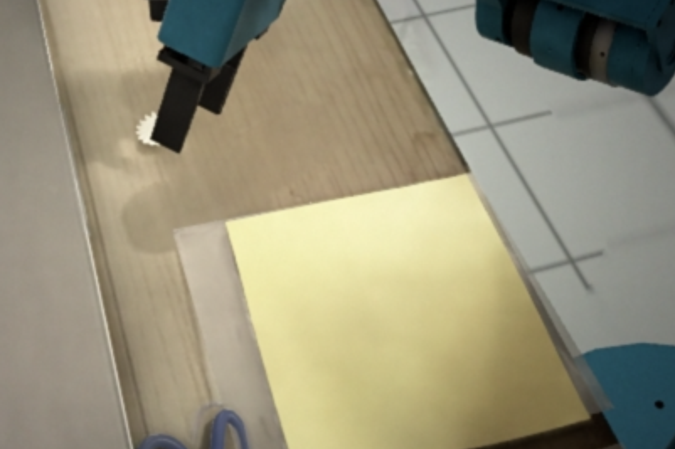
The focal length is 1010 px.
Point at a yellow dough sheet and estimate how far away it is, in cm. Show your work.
Position in the image: (379, 276)
Edge pixels: (262, 359), (526, 289)
Span in pixels = sqrt((526 - 262)^2 + (359 - 289)^2) = 273 px
Real span ≈ 21.0 cm
Depth = focal length * real span / span in pixels = 1010 * 21.0 / 273 = 77.7 cm
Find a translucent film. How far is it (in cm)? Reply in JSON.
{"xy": [231, 343], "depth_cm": 74.5}
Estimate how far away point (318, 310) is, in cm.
76.1
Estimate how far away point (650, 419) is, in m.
1.375
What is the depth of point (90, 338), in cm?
54.9
